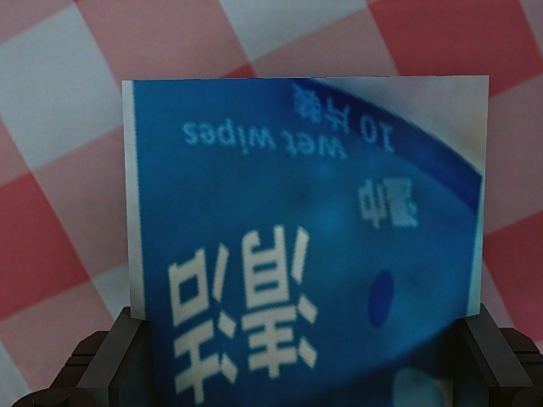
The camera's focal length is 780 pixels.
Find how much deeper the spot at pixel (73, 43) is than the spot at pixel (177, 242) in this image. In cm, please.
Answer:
4.5
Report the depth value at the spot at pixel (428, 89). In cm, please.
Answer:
13.3
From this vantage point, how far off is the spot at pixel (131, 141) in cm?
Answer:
13.7
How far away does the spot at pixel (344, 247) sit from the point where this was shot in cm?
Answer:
13.3
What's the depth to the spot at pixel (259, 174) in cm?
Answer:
13.4
